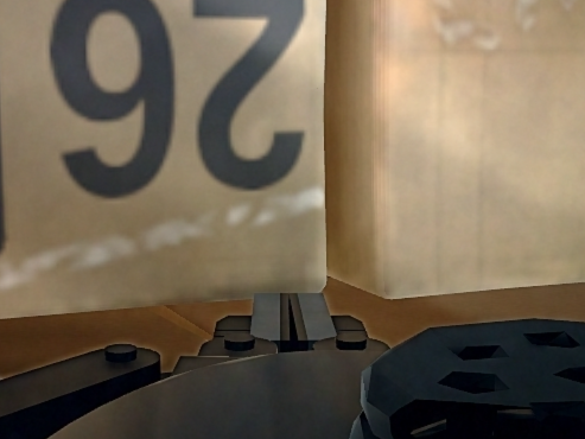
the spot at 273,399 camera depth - 7 centimetres
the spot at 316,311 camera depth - 19 centimetres
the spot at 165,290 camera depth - 21 centimetres
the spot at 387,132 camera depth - 22 centimetres
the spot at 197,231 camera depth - 21 centimetres
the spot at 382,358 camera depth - 2 centimetres
